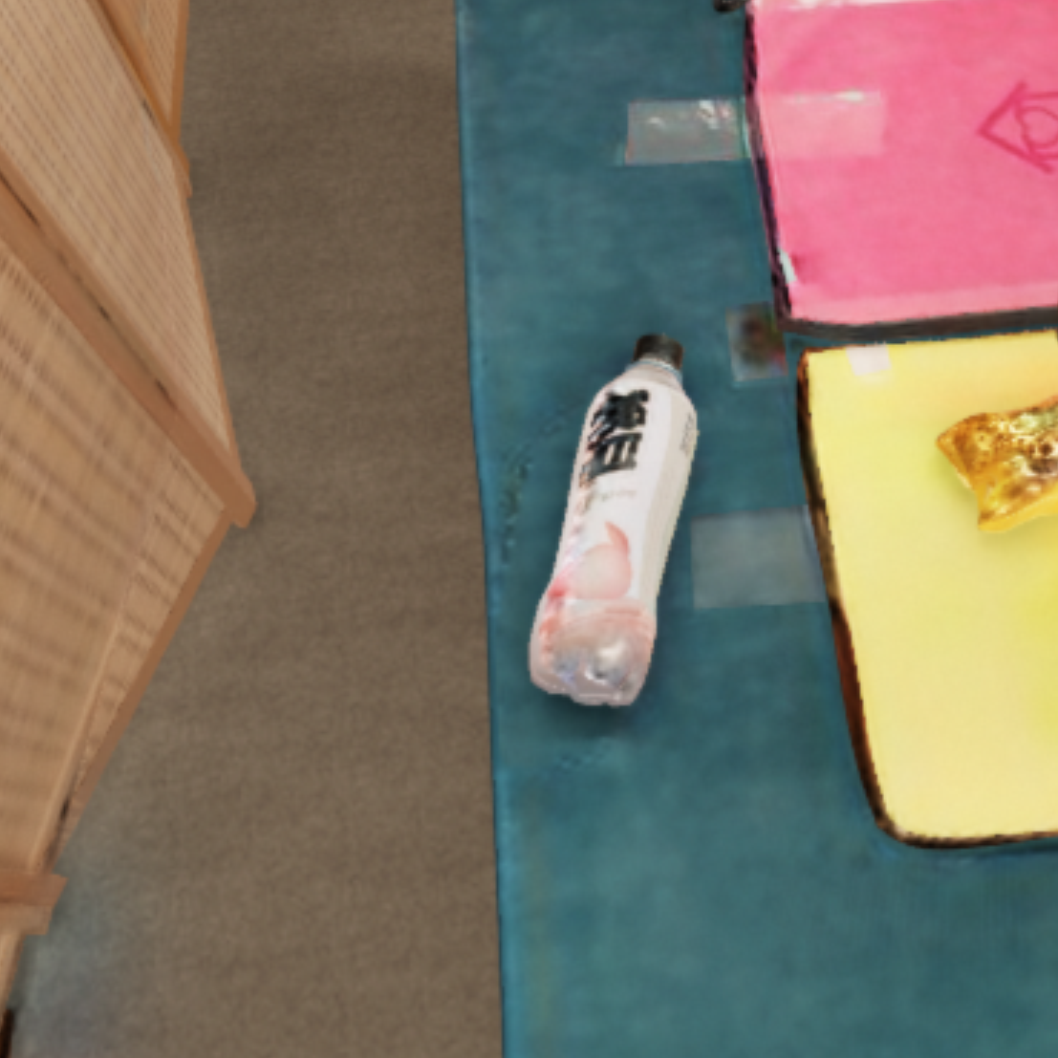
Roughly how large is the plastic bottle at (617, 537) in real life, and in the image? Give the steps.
Real size ≈ 19.5 cm
Edge pixels: (577, 702), (662, 361)
Apparent size = sqrt((662 - 577)^2 + (702 - 361)^2) = 351 px
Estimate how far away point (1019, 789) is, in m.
0.558
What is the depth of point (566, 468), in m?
0.635
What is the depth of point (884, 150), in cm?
71.4
